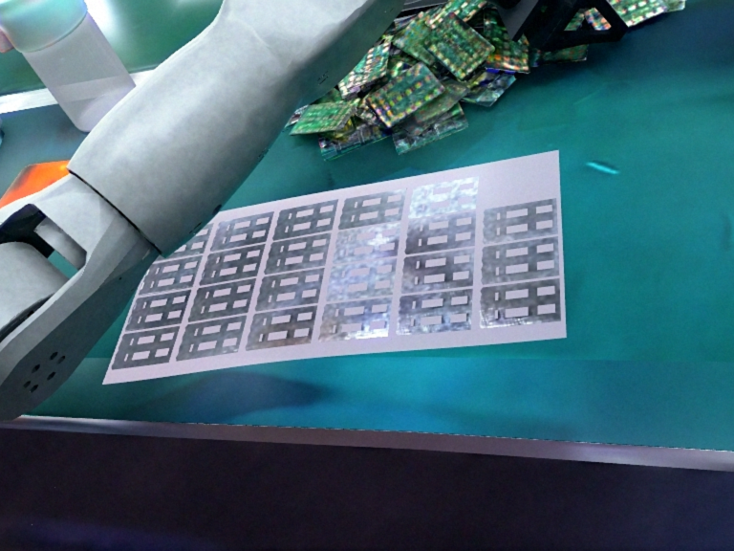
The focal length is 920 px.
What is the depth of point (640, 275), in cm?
61.3
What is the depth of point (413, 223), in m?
0.730
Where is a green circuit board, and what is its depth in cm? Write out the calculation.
Position in the image: (462, 59)
Opposite edges: (442, 64), (473, 29)
Size in the image = sqrt((473 - 442)**2 + (64 - 29)**2) = 47 px
Physical size ~ 4.0 cm
Distance from the camera = focal length * physical size / size in the image = 920 * 4.0 / 47 = 78.3 cm
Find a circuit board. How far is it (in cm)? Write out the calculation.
Position in the image: (389, 101)
Opposite edges: (374, 115), (433, 75)
Size in the image = sqrt((433 - 374)**2 + (115 - 75)**2) = 71 px
Physical size ~ 6.4 cm
Distance from the camera = focal length * physical size / size in the image = 920 * 6.4 / 71 = 82.9 cm
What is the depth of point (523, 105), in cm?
78.3
